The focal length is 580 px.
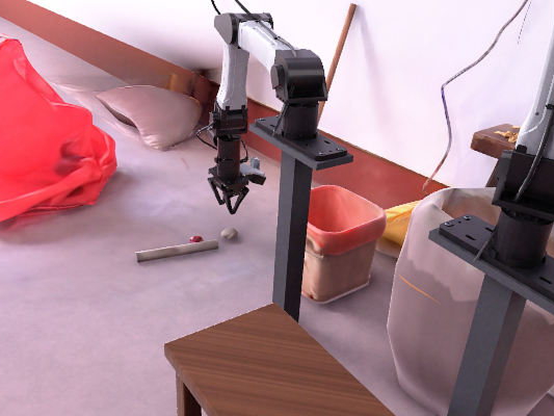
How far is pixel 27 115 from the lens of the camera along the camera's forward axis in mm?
1565

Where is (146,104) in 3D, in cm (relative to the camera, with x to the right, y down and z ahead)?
(-47.4, -37.5, 212.3)

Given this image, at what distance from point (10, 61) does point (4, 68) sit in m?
0.02

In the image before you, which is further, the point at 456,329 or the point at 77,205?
the point at 77,205

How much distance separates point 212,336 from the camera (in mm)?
880

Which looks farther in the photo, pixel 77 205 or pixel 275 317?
pixel 77 205

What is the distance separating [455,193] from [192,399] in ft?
1.95

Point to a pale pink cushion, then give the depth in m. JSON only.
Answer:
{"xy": [153, 112], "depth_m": 2.089}

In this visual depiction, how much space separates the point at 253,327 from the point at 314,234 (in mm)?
366

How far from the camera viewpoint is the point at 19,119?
5.145 feet

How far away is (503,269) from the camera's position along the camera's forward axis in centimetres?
68.7

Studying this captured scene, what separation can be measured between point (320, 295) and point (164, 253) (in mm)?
404

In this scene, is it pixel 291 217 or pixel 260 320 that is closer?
pixel 260 320

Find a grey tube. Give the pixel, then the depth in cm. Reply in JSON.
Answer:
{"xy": [158, 255], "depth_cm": 142.7}

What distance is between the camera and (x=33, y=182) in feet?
5.21

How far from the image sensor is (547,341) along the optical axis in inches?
35.41

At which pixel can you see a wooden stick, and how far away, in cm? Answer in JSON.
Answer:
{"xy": [340, 49], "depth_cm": 156.8}

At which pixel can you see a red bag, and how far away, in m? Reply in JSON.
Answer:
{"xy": [24, 156], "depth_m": 1.592}

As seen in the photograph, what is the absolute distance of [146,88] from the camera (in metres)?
2.26

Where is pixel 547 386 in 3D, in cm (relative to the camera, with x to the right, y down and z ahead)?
(45.7, 30.1, 96.3)

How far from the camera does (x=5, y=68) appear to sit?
1505 mm
